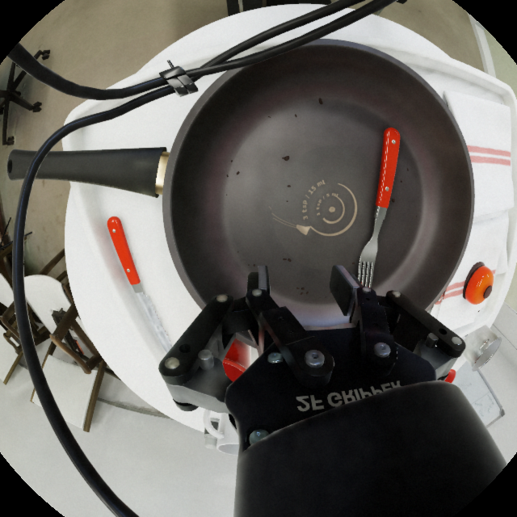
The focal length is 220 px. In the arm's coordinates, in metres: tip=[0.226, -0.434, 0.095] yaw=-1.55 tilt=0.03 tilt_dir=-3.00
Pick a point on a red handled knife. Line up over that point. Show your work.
Red handled knife: pixel (119, 241)
Where the gripper would land: (288, 245)
Gap right in the picture ≈ -0.190 m
Gap up in the picture ≈ 0.010 m
Picture right, in the arm's axes = (cos(yaw), sin(yaw)) = (cos(-1.55), sin(-1.55)) = (0.021, -1.000)
Picture up, in the arm's axes = (-sin(yaw), cos(yaw)) = (1.000, 0.021)
Move = gap right × picture right + gap up × picture up = -0.190 × (0.021, -1.000) + 0.010 × (1.000, 0.021) = (0.006, 0.190) m
New position = tip + move = (0.226, -0.434) + (0.006, 0.190) = (0.232, -0.244) m
Distance to move = √(0.006² + 0.190²) = 0.190 m
Lined up before the move (within 0.02 m)? 0.190 ≥ 0.02, so no
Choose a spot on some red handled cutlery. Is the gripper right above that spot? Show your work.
Red handled cutlery: pixel (380, 203)
Where the gripper would land: (288, 245)
Gap right in the picture ≈ 0.096 m
Gap up in the picture ≈ 0.051 m
Picture right, in the arm's axes = (cos(yaw), sin(yaw)) = (cos(-1.55), sin(-1.55)) = (0.021, -1.000)
Picture up, in the arm's axes = (-sin(yaw), cos(yaw)) = (1.000, 0.021)
Move = gap right × picture right + gap up × picture up = 0.096 × (0.021, -1.000) + 0.051 × (1.000, 0.021) = (0.053, -0.095) m
New position = tip + move = (0.226, -0.434) + (0.053, -0.095) = (0.279, -0.529) m
Distance to move = √(0.053² + (-0.095)²) = 0.109 m
Lined up (within 0.02 m)? 0.109 ≥ 0.02, so no
